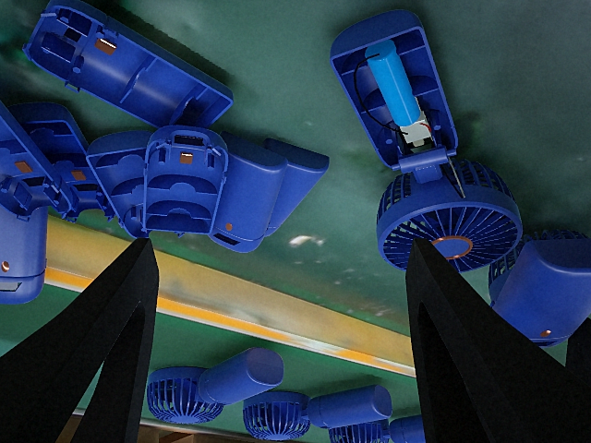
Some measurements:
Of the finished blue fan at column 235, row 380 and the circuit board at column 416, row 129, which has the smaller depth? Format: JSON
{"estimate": "circuit board"}

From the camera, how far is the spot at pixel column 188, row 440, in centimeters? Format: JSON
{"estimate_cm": 82.8}

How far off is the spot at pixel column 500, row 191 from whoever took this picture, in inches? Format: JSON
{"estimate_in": 12.3}

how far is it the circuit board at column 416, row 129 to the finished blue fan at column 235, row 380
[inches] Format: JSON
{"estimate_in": 11.7}

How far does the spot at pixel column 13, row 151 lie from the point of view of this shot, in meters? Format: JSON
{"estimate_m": 0.287}

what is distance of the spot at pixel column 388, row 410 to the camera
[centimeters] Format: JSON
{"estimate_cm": 59.1}

